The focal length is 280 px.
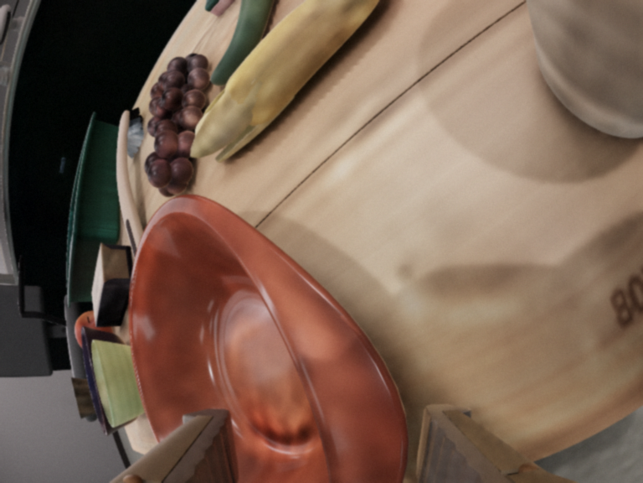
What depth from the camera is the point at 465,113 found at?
0.084m

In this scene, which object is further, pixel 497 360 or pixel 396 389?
pixel 497 360

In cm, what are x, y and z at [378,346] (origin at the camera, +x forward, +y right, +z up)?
(9.9, 2.1, -3.9)

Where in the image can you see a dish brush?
(130, 137)

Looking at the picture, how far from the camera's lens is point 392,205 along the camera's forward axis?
0.100m

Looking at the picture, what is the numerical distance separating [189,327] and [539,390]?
0.568 ft

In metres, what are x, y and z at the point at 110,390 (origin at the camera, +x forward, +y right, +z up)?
(0.160, -0.170, -0.120)

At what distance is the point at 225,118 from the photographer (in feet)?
0.414

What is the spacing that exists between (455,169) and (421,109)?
0.091 feet

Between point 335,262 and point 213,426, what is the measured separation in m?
0.076

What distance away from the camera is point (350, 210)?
0.111 m

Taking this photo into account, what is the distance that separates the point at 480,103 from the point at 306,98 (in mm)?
85

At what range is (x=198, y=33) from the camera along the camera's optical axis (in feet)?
0.830

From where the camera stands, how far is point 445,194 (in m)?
0.088

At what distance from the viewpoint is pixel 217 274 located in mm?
140

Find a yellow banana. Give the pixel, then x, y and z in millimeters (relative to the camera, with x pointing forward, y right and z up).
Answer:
[272,61], at (107, -22, 80)

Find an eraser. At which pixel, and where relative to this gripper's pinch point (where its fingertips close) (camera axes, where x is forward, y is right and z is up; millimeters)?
(119, 280), offset (195, -232, 12)

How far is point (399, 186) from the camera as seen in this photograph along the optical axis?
9.9 cm

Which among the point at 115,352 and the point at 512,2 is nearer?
the point at 512,2
